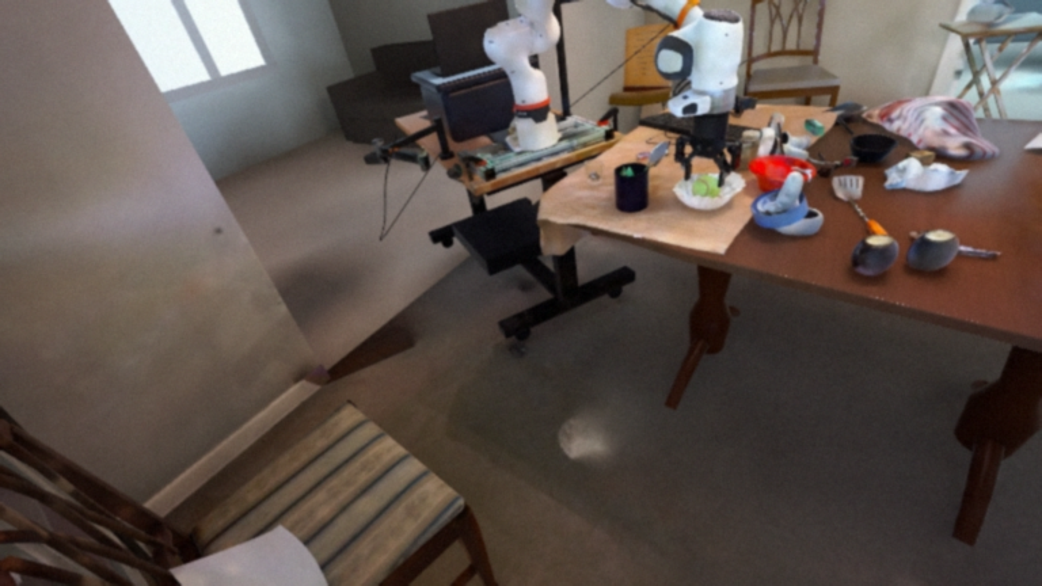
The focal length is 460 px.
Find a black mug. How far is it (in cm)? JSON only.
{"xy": [626, 186], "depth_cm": 107.9}
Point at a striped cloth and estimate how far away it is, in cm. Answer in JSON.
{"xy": [938, 132], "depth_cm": 109.8}
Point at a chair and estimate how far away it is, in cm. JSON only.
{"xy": [362, 501], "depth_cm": 96.5}
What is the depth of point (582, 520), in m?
1.319
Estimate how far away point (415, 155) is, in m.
1.268
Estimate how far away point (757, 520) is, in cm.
124.4
